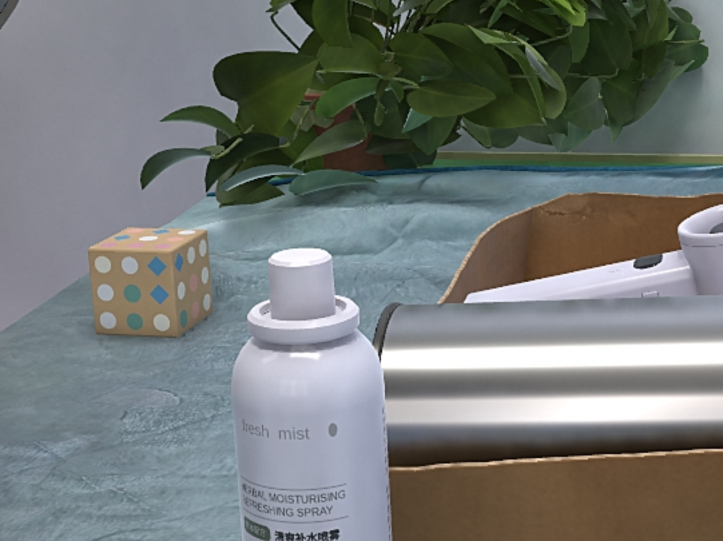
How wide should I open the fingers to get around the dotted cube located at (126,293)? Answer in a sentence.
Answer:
The real-world width of the dotted cube located at (126,293) is close to 77 millimeters.
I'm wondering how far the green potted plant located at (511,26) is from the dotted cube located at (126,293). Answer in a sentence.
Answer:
The vector from the dotted cube located at (126,293) to the green potted plant located at (511,26) has a length of 415 millimeters.
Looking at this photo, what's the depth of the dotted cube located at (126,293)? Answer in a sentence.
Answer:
The dotted cube located at (126,293) sits 958 millimeters from the camera.
